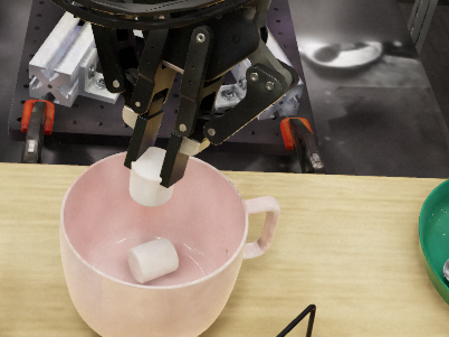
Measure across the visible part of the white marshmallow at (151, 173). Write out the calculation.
Physical size ≈ 3.8 cm
Opposite edges: (151, 146), (151, 206)
Apparent size = 206 - 146 = 60 px
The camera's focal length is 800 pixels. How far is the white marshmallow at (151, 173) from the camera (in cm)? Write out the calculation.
Depth = focal length · physical size / apparent size = 800 · 3.8 / 60 = 50.7 cm
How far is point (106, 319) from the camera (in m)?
0.520
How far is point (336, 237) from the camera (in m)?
0.660
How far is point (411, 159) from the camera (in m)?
0.827
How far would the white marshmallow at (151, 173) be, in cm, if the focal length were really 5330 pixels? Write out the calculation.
Depth = focal length · physical size / apparent size = 5330 · 3.8 / 60 = 337.6 cm
